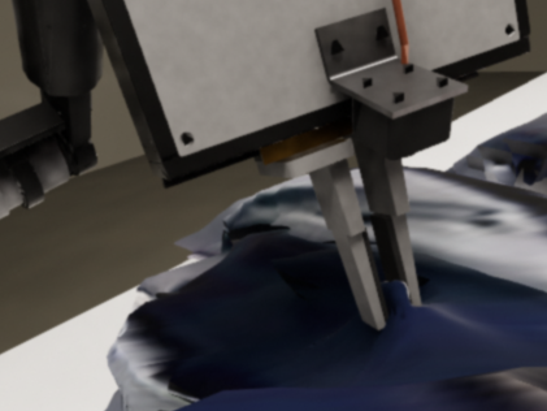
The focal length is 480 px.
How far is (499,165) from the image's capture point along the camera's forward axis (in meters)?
0.628

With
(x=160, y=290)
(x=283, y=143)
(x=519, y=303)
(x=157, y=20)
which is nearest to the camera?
(x=157, y=20)

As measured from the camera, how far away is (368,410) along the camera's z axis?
0.112 metres

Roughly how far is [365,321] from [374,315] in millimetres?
12

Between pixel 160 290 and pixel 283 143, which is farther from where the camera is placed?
pixel 160 290

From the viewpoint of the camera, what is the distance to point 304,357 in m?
0.231

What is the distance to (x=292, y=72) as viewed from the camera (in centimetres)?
16.5

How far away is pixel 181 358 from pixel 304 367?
0.239 ft

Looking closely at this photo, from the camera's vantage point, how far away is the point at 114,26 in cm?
14.5

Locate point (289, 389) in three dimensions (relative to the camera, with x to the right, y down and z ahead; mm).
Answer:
(4, 48, 121)

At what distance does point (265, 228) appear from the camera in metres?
0.418

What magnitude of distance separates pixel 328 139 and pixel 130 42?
2.91 inches

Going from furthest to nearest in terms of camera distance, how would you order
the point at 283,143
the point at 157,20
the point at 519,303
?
the point at 519,303 > the point at 283,143 > the point at 157,20

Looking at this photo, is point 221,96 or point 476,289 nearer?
point 221,96

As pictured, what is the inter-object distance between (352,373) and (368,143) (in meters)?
0.097

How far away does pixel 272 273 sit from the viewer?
13.59 inches

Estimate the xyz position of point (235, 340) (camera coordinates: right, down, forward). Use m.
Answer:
(-0.023, 0.079, 0.274)

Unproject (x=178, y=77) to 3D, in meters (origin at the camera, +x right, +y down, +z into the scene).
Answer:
(-0.030, -0.039, 0.152)

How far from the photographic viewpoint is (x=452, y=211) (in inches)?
13.14

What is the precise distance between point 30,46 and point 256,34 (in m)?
0.210

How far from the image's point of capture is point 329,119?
0.564 ft

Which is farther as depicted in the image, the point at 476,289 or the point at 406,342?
the point at 476,289

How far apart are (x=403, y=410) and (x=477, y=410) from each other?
0.017 meters
